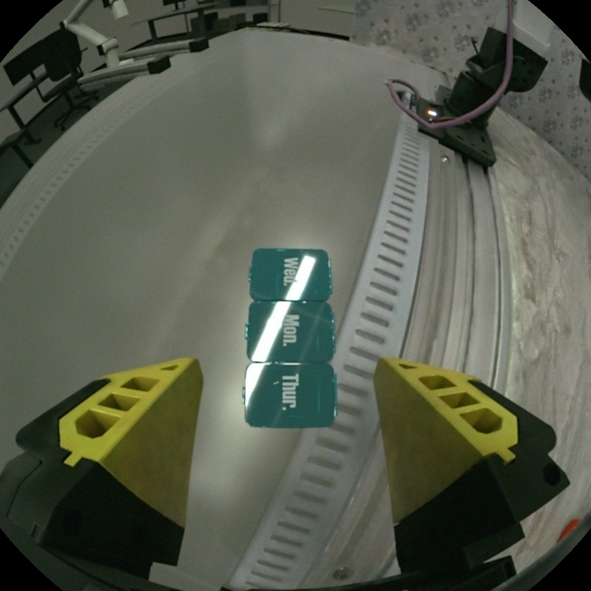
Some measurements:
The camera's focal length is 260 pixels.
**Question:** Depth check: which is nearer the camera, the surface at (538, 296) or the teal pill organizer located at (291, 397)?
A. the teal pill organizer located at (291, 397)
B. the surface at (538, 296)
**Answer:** A.

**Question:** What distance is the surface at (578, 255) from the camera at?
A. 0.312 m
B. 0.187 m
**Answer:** B.

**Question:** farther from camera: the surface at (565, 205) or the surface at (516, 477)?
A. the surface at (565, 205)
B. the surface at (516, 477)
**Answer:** A.

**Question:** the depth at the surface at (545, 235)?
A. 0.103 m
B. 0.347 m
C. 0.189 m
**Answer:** C.

